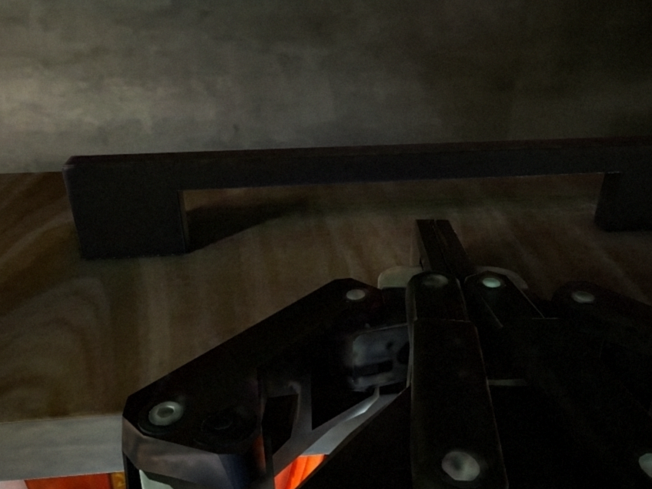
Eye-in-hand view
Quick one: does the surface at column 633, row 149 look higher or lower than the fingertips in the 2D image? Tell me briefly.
The surface at column 633, row 149 is higher in the 2D image.
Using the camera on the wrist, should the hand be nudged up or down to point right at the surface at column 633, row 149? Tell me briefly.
Up in the wrist-cam view.
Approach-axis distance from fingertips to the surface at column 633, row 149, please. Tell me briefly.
2.9 centimetres from the fingertips.
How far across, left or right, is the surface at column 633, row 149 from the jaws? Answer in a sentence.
My estimate is 7.3 centimetres to the right.
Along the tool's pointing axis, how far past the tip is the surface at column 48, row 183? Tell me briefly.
7.6 centimetres from the fingertips.
